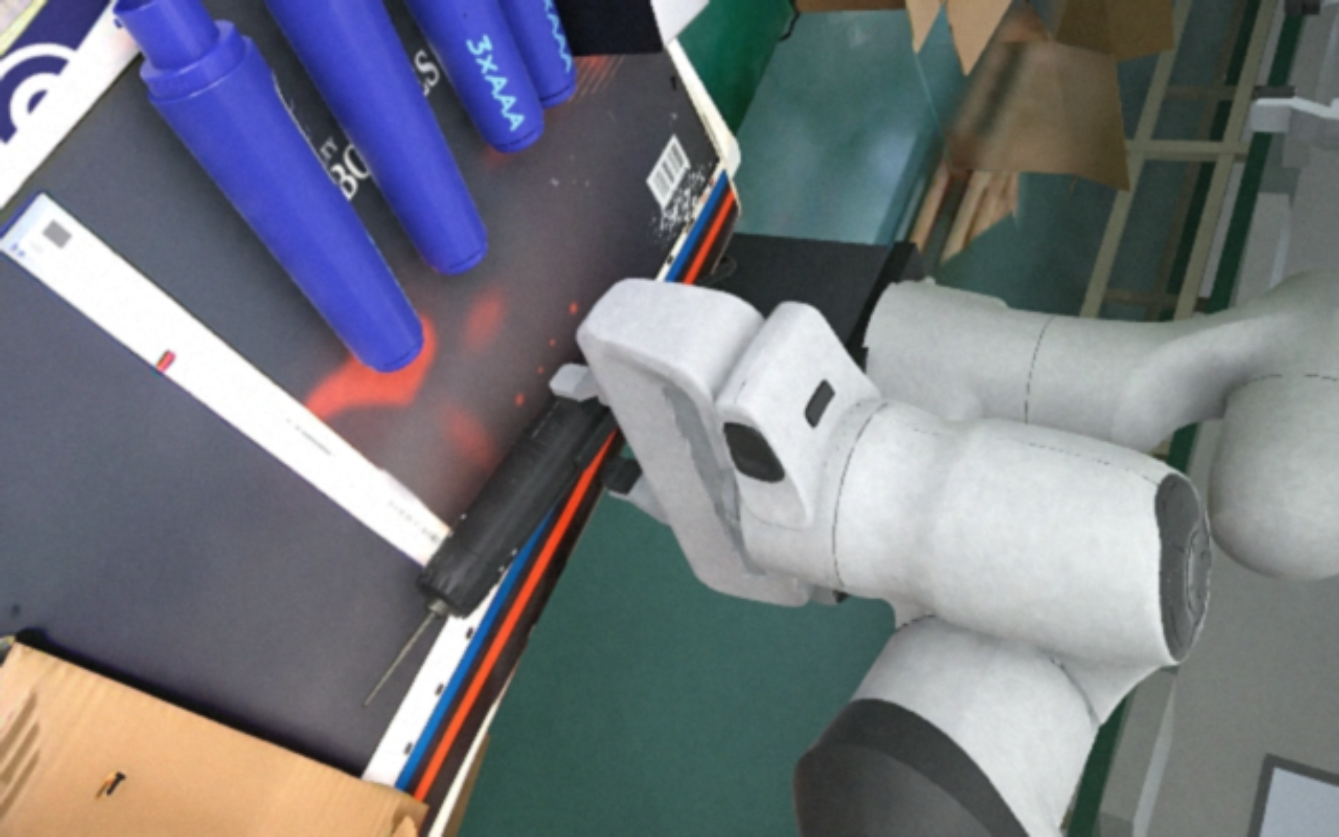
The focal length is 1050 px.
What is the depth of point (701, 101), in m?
0.663
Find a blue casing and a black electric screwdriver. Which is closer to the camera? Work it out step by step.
Blue casing: at (342, 51), depth: about 39.8 cm
Black electric screwdriver: at (459, 589), depth: about 50.5 cm
Comparison: 39.8 < 50.5
Closer to the camera: blue casing
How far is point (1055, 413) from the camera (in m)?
0.838
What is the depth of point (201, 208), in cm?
39.9
